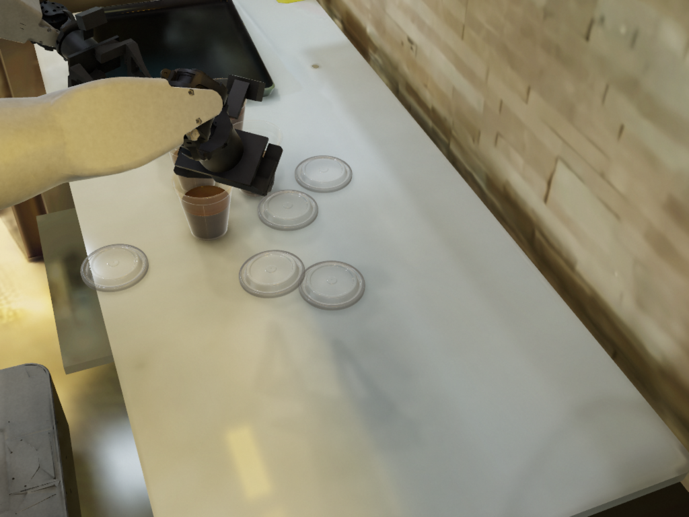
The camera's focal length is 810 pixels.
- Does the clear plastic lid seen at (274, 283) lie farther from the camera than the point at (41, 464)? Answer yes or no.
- no
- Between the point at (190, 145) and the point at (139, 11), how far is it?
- 958 mm
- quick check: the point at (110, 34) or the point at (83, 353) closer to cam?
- the point at (83, 353)
